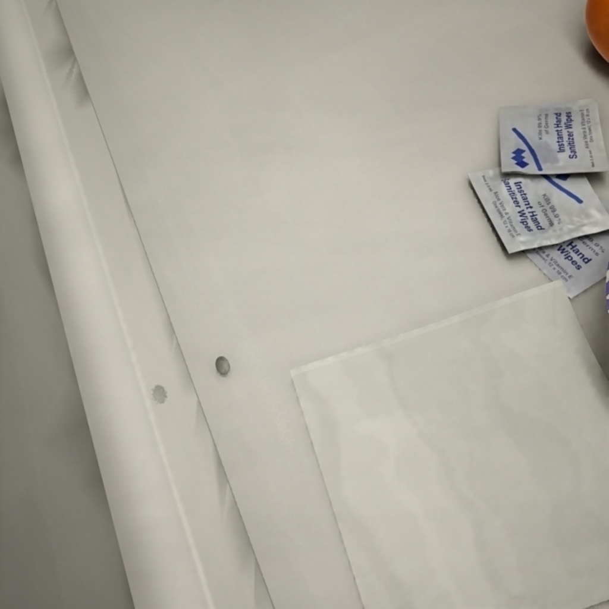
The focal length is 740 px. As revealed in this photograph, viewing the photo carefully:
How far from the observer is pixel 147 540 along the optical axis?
0.681 feet

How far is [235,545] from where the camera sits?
26.8cm

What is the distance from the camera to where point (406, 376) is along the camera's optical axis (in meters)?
0.33

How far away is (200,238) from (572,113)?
0.21 metres

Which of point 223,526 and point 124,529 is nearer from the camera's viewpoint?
point 124,529

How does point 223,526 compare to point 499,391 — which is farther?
point 499,391

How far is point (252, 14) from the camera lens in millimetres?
487

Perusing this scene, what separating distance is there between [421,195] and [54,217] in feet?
0.61

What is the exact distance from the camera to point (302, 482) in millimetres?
313

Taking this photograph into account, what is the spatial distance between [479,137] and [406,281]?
9.8 centimetres

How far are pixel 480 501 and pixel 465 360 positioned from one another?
6.3 centimetres

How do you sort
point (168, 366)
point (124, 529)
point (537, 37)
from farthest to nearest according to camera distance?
point (537, 37) → point (168, 366) → point (124, 529)

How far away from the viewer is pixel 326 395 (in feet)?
1.09

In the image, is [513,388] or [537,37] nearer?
[513,388]

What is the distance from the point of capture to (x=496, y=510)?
291 millimetres

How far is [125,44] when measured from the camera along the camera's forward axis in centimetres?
49.5

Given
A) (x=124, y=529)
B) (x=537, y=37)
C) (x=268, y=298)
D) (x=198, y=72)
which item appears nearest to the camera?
(x=124, y=529)

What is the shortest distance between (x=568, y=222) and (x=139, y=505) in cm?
24.1

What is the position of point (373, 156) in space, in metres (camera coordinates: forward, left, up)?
(0.402, -0.037, 0.080)

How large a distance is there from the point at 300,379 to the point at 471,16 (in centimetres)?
25.5

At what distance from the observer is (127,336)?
24.6 cm

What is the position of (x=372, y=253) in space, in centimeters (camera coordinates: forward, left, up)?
(36.9, -3.4, 2.5)

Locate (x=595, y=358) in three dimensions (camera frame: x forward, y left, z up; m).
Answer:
(0.317, -0.124, -0.023)
